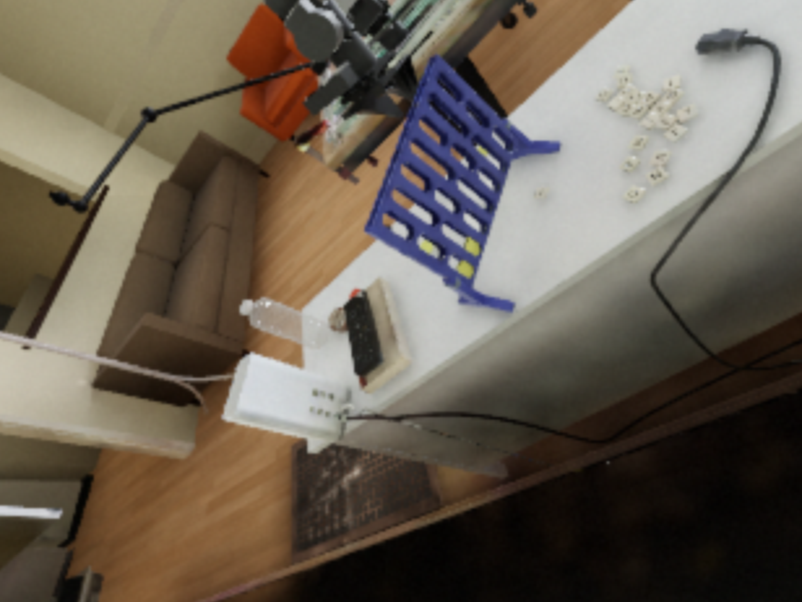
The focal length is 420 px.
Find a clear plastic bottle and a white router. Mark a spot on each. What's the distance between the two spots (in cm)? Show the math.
Clear plastic bottle: at (287, 319), depth ≈ 86.0 cm
White router: at (269, 389), depth ≈ 68.0 cm
Offset in the image plane ≈ 8.9 cm
Depth offset = 86.0 − 68.0 = 18.0 cm
Distance = √(offset in the image plane² + depth offset²) = √(8.9² + 18.0²) = 20.1 cm
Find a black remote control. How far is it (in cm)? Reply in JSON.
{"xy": [368, 345], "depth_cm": 72.9}
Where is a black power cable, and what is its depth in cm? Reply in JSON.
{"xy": [735, 40], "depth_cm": 50.0}
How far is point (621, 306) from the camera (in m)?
0.643
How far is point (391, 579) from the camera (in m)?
1.278
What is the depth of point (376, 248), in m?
0.928
